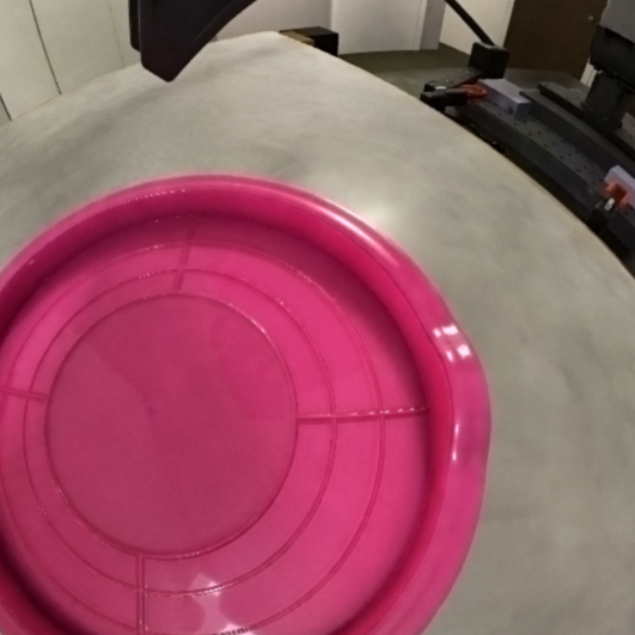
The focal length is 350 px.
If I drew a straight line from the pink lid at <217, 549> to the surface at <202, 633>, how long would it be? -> Approximately 1.0 inches
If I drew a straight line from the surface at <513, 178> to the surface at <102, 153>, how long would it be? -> Approximately 16.4 inches
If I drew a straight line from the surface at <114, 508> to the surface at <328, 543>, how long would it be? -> Approximately 2.3 inches
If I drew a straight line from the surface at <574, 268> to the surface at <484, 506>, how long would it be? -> Approximately 7.6 inches
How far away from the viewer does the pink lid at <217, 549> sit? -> Approximately 2.9 inches
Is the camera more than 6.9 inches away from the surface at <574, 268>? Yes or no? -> Yes
